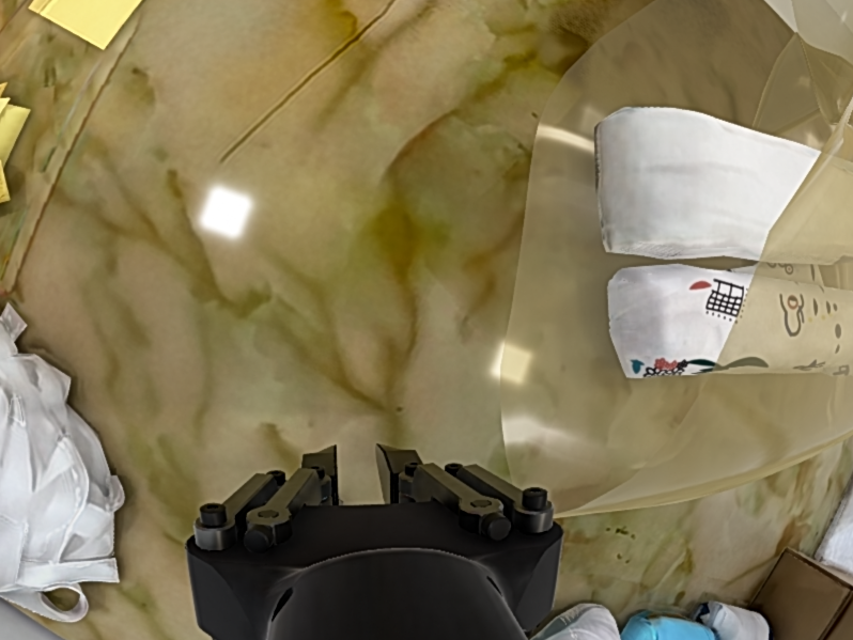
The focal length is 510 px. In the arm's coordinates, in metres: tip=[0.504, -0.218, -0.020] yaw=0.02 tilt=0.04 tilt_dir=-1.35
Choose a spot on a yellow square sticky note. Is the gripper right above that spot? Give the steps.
Yellow square sticky note: at (81, 4)
Spot straight below the gripper: (350, 419)
Error right in the picture ≈ -0.171 m
Error up in the picture ≈ 0.260 m
Picture right, in the arm's axes = (cos(yaw), sin(yaw)) = (cos(0.02), sin(0.02)) = (1.000, 0.020)
Picture up, in the arm's axes = (-sin(yaw), cos(yaw)) = (-0.020, 1.000)
Move = error right * picture right + error up * picture up = -0.171 * (1.000, 0.020) + 0.260 * (-0.020, 1.000) = (-0.176, 0.257) m
New position = tip + move = (0.504, -0.218) + (-0.176, 0.257) = (0.328, 0.039) m
Length of the move = sqrt((-0.176)^2 + 0.257^2) = 0.311 m
Lined up (within 0.02 m)? 0.311 >= 0.02, so no
